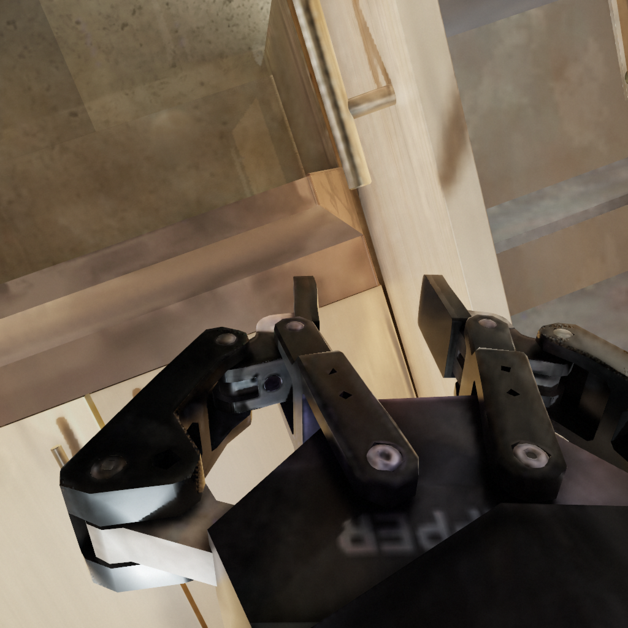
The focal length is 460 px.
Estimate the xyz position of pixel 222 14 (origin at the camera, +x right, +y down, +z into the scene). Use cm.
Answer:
(-15.1, -49.8, 76.8)

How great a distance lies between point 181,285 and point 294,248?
131 millimetres

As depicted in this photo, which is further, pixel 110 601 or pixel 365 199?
pixel 110 601

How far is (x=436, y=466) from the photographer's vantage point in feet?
0.28

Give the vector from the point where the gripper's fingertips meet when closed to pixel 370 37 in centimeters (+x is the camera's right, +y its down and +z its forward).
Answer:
(0.9, -13.4, 5.7)

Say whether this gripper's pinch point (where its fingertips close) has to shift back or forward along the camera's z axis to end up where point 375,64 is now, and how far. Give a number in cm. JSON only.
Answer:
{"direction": "forward", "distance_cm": 6.5}

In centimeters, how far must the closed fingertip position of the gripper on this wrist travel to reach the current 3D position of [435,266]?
9.4

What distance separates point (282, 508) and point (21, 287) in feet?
1.36

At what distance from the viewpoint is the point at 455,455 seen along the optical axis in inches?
3.47

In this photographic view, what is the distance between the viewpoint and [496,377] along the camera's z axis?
0.10 meters

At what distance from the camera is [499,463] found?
7.8 centimetres

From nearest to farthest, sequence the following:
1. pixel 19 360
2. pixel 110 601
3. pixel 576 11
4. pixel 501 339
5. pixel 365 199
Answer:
1. pixel 501 339
2. pixel 365 199
3. pixel 19 360
4. pixel 110 601
5. pixel 576 11

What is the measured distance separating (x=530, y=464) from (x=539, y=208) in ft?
2.62

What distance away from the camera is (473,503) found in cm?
7.8

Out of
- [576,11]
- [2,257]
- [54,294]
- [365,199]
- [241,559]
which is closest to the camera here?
[241,559]

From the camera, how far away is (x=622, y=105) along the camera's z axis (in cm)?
94.4

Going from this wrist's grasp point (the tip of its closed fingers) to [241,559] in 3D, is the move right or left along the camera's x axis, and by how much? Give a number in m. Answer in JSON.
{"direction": "left", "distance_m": 0.031}

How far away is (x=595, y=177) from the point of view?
0.87m

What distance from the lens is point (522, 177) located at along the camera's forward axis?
943mm

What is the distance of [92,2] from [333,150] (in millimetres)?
500

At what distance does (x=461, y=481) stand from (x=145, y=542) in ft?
0.18

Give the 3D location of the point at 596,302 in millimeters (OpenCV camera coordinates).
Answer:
(566, -24, 926)

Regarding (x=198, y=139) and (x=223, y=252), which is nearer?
(x=223, y=252)

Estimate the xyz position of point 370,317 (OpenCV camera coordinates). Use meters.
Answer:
(0.075, 0.005, 0.608)

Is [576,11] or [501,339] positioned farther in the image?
[576,11]

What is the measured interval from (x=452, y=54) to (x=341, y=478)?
98.0 cm

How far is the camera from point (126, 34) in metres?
0.75
